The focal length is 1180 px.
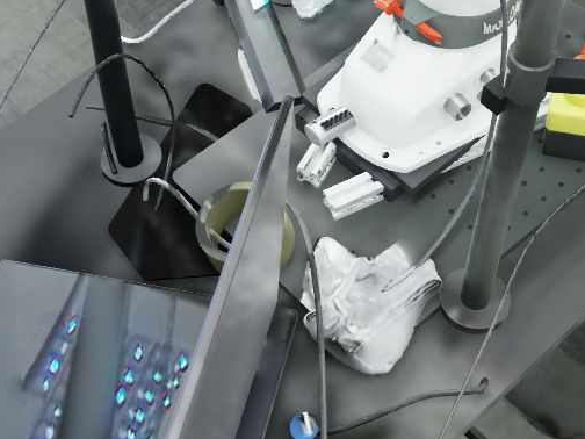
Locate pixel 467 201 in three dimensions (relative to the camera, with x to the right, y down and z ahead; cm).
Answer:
(17.3, -1.8, 118.3)

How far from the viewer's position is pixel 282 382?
3.749 feet

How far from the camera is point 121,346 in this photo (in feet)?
3.758

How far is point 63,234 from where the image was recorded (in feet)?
4.078

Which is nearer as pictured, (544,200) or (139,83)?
(544,200)

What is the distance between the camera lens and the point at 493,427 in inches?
75.55

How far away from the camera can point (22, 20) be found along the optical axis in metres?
2.585

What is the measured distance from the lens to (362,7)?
139.9 cm

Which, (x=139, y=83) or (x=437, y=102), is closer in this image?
(x=437, y=102)

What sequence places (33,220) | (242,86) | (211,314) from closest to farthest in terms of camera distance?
1. (211,314)
2. (33,220)
3. (242,86)

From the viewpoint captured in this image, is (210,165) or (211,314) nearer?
(211,314)

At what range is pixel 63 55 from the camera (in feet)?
8.291

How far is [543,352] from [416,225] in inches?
7.09

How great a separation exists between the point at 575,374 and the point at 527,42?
53.02 inches

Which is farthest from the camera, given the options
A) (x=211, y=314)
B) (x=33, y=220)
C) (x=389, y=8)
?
(x=33, y=220)

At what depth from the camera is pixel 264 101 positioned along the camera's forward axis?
1.307 meters

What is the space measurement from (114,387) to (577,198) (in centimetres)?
51.5

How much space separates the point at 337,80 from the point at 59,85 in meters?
1.334

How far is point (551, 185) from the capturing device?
124.0 cm

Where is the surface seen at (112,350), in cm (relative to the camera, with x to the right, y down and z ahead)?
(-17.5, 12.7, 114.3)

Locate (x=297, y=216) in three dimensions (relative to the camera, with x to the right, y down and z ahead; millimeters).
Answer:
(5, -3, 1174)

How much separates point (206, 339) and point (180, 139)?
1.823 ft

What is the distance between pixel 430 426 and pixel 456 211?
0.710 feet
